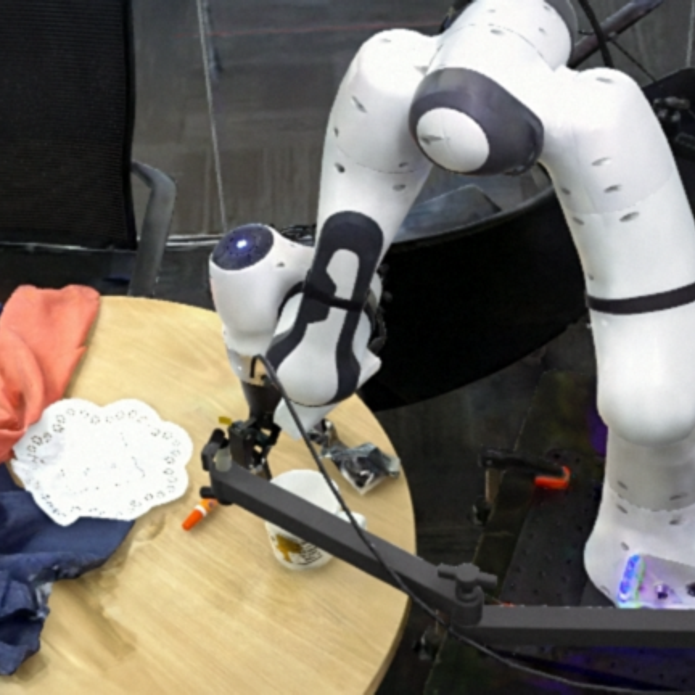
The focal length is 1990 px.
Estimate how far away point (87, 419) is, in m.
2.551
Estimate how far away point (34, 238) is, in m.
3.262
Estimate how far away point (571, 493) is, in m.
2.279
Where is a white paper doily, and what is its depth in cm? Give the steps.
Position in the image: (92, 448)
Opposite edges: (11, 462), (186, 462)
Span in pixels = 186 - 11 = 175 px
Actual span ≈ 21.7 cm
Distance from the camera = focal length * actual span / span in pixels = 1990 * 21.7 / 175 = 246.8 cm
